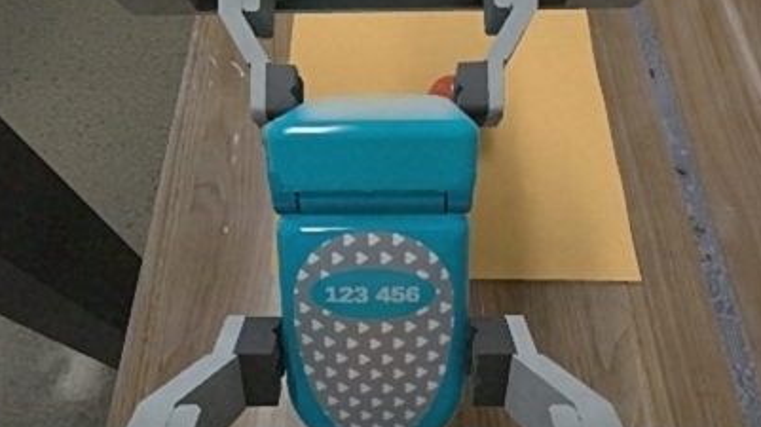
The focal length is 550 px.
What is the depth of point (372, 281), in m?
0.134
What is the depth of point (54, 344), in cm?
128.8
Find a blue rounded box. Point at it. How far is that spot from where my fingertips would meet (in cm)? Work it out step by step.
Where the fingertips would meet: pixel (375, 332), depth ≈ 15.3 cm
Blue rounded box: pixel (340, 300), depth ≈ 13.6 cm
Forward = object depth - fingertip depth = 13.6 - 15.3 = -1.7 cm
Right of the fingertips ≈ -0.9 cm
Down from the fingertips ≈ -1.1 cm
Straight-line distance = √(forward² + right² + down²) = √((-1.7)² + (-0.9)² + (-1.1)²) = 2.2 cm
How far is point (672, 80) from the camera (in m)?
0.538
